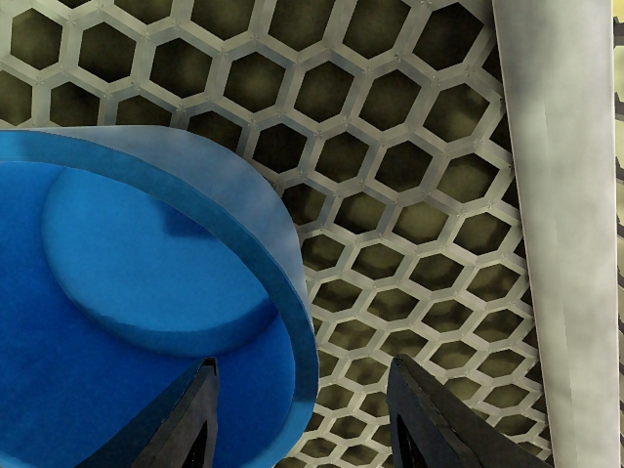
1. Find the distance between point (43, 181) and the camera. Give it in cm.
About 12 cm
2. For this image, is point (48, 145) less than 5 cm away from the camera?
Nope
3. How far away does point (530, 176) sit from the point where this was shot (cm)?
About 11 cm
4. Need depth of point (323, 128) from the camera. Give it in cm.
About 12 cm
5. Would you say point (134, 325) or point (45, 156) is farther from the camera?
Point (134, 325)
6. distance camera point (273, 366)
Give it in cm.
About 12 cm
